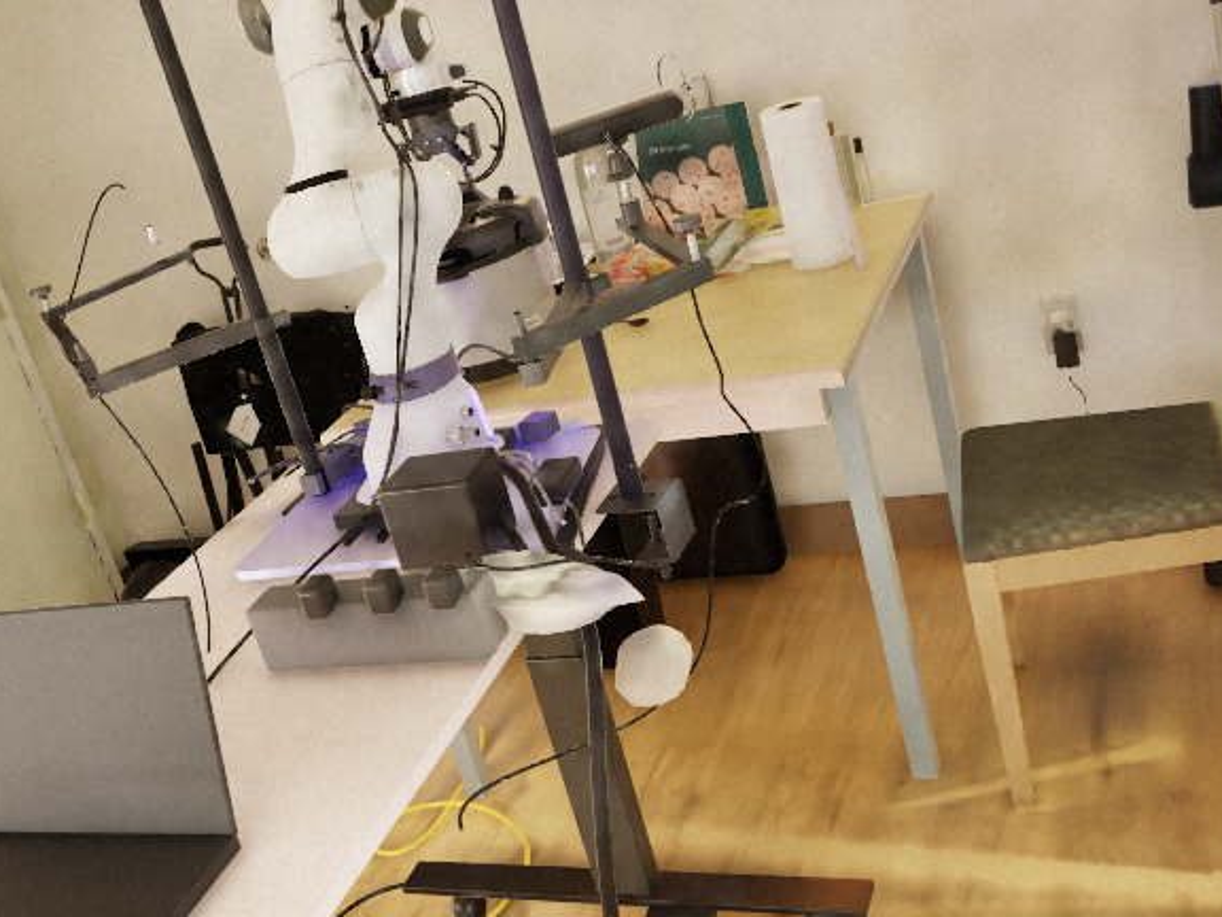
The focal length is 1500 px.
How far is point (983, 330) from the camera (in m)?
2.97
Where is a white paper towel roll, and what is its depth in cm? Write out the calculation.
Location: (796, 128)
Edge pixels: (789, 99), (831, 265)
Size in the image = sqrt((831 - 789)**2 + (265 - 99)**2) = 171 px
True size ~ 29.3 cm
Distance from the camera = focal length * true size / size in the image = 1500 * 29.3 / 171 = 257.0 cm
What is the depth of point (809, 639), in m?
3.01
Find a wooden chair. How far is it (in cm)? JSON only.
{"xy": [1193, 487], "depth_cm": 216.0}
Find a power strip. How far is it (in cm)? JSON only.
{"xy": [355, 612], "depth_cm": 157.2}
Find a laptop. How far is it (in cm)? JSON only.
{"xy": [45, 786], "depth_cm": 143.1}
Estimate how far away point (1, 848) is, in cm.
144.1
